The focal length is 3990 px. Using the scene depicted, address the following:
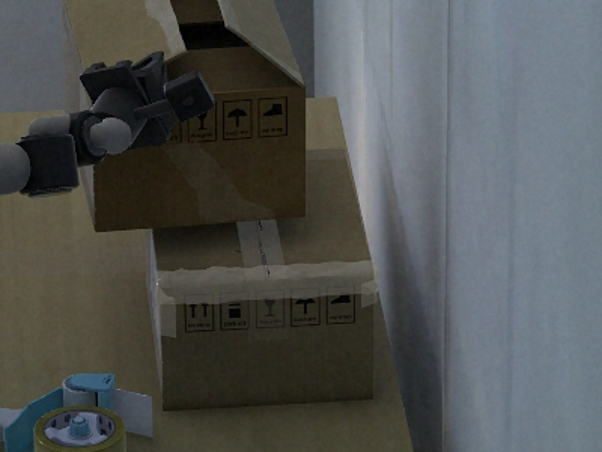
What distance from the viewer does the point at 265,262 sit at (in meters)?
4.419

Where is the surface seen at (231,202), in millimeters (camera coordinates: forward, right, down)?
(4424, -78, -26)

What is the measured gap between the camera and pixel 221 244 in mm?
4461

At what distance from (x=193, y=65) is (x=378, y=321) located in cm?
41.0

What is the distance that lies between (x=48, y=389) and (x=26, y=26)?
173.3cm

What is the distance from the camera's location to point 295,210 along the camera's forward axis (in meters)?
4.442

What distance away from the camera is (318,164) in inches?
182.24

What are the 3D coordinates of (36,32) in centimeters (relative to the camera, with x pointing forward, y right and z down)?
(616.0, -40.8, -29.9)

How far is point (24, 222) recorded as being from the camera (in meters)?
4.849

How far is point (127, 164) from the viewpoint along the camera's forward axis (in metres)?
4.381

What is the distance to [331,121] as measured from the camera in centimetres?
508.2

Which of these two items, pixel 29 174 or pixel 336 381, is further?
pixel 336 381

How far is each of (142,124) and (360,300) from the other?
1.105 ft

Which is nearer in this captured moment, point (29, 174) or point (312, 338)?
point (29, 174)

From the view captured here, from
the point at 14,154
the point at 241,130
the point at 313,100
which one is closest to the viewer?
the point at 14,154

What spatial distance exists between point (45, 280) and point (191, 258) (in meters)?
0.340

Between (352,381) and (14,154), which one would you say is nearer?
(14,154)

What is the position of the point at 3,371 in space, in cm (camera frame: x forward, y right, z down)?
(453.4, -33.8, 16.5)

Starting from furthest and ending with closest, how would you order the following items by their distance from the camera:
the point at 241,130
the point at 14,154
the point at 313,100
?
the point at 313,100 > the point at 241,130 > the point at 14,154

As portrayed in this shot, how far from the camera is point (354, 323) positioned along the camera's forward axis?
4.424m

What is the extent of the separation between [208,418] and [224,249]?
0.189 meters

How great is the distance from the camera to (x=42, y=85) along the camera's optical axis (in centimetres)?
620.4

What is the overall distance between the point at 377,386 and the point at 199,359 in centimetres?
21.4
